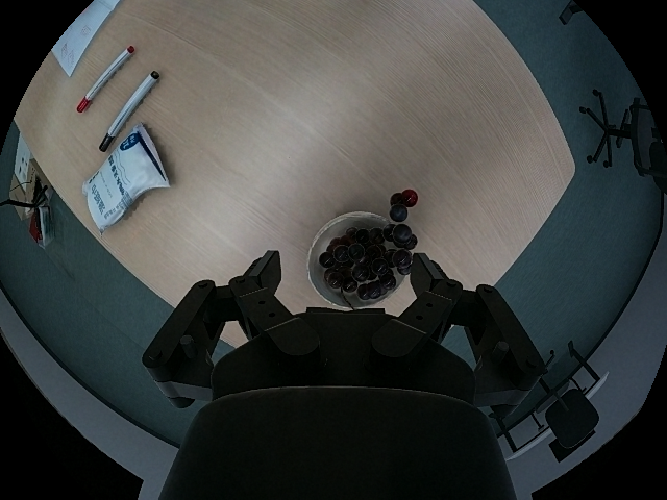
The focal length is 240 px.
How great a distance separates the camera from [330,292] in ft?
0.948

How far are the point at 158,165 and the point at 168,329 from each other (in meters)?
0.264

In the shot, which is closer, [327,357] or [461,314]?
[327,357]

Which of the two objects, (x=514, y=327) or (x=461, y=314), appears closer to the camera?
(x=514, y=327)

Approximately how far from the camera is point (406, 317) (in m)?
0.075

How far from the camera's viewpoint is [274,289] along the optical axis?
0.140m

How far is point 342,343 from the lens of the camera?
73 mm

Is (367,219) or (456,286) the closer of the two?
(456,286)

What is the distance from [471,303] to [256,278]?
0.105 m

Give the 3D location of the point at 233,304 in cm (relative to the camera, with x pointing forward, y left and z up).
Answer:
(10.5, 4.8, -2.6)

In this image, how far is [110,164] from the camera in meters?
0.209

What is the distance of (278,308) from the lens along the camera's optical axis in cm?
8.1

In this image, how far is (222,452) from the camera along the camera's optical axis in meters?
0.021

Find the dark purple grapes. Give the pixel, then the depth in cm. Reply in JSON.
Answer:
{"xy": [344, 256], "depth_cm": 25.1}

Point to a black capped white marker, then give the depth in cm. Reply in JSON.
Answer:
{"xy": [130, 106], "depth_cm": 19.7}

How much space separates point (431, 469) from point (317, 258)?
10.68 inches

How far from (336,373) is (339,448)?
42 mm

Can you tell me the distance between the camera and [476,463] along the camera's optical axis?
1.9cm

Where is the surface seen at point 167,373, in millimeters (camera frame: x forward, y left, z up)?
(57, 54, -40)
